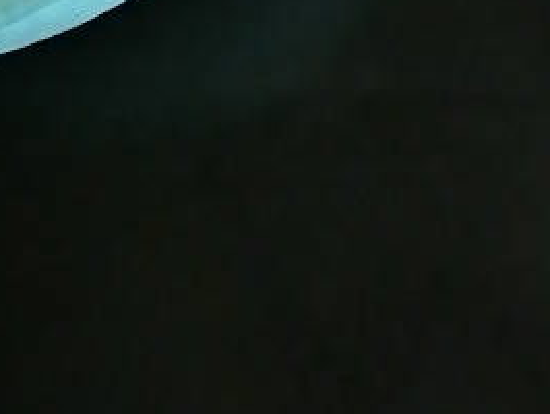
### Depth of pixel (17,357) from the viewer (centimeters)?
19.8 centimeters

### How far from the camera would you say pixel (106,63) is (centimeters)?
19.3 centimeters

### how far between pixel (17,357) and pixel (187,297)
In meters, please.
0.036 meters

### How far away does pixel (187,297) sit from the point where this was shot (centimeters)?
19.2 centimeters

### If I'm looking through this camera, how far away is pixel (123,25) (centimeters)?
19.2 centimeters

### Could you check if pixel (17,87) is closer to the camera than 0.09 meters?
no

